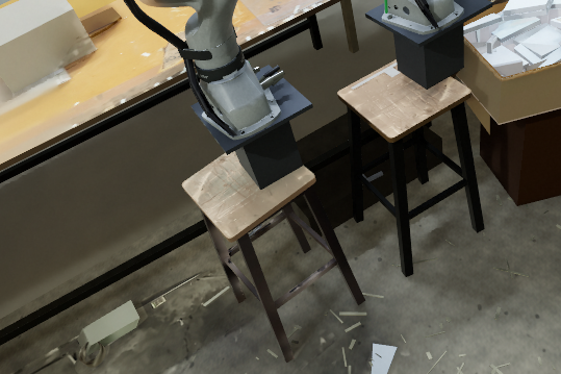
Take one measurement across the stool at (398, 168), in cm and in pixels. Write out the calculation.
True span ≈ 41.6 cm
Endpoints: (350, 174), (473, 159)
Span in pixels = √((473 − 350)² + (174 − 159)²) = 124 px
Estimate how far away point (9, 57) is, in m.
1.65
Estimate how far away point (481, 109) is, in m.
1.93
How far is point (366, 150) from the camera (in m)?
2.17
